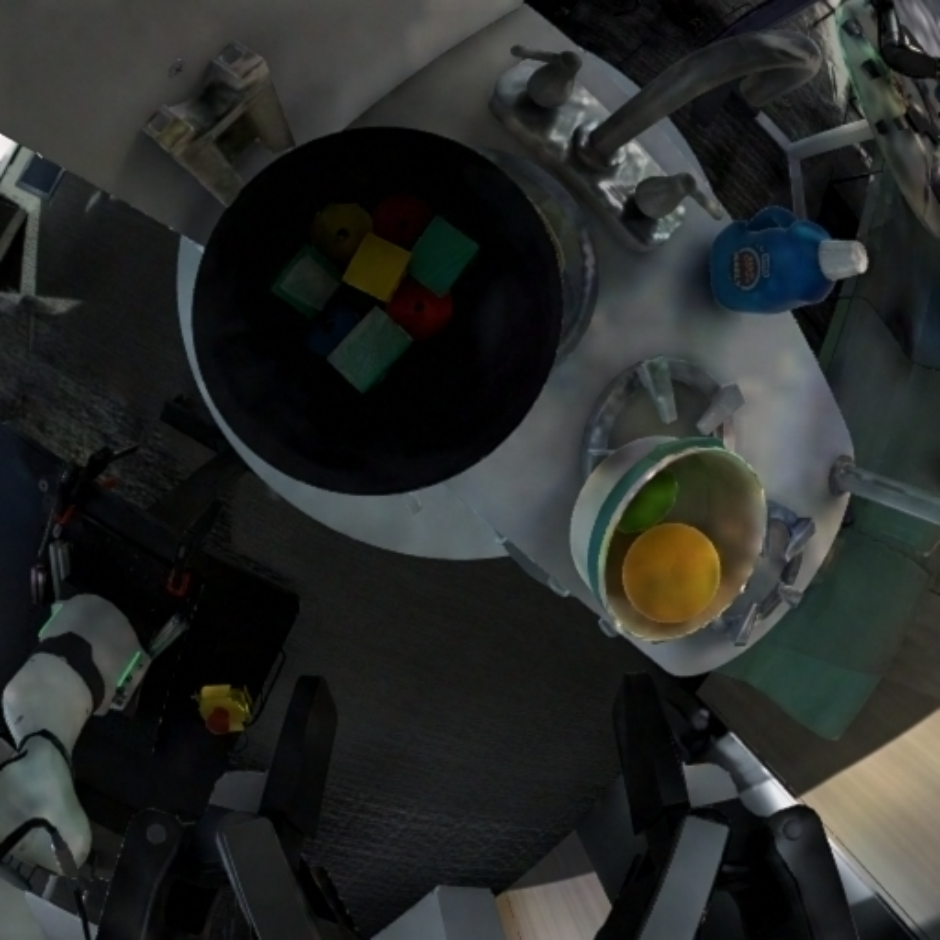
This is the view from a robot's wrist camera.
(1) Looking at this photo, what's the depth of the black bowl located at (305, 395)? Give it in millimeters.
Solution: around 249 mm
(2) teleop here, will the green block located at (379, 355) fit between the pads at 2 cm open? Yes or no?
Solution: no
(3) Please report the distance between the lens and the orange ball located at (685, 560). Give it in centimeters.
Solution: around 25.4 cm
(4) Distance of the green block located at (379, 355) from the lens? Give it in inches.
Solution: around 8.9 in
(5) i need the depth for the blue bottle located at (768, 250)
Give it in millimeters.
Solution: around 236 mm
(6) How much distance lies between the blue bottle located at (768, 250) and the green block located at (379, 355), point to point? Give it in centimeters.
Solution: around 24.8 cm
